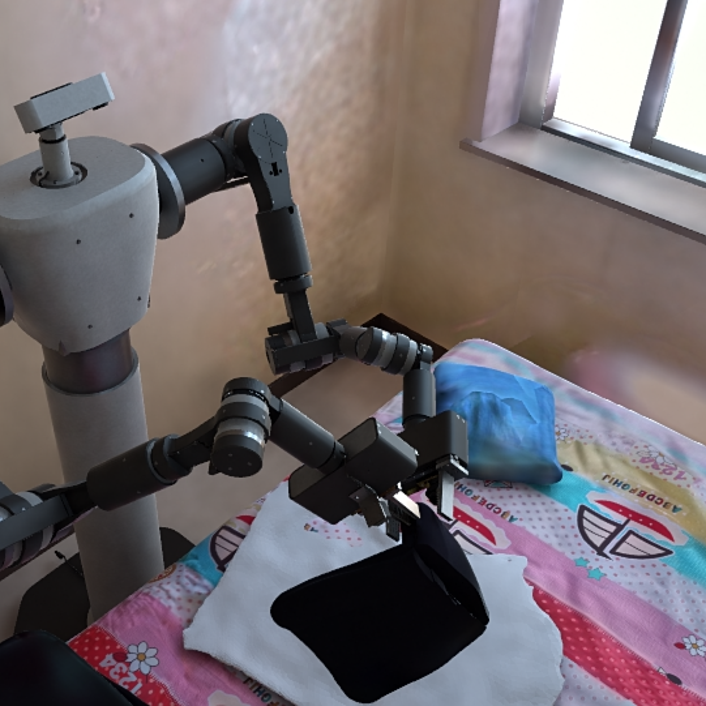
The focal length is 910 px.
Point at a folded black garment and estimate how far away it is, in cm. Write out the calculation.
Position in the image: (377, 627)
Opposite edges: (318, 658), (467, 558)
Span in the image = sqrt((467 - 318)^2 + (658 - 558)^2) = 179 px
Real span: about 25.2 cm
Distance = focal length * real span / span in the image = 910 * 25.2 / 179 = 128.1 cm
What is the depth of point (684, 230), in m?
2.109
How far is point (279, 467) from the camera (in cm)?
262.2
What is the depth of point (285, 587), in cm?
165.9
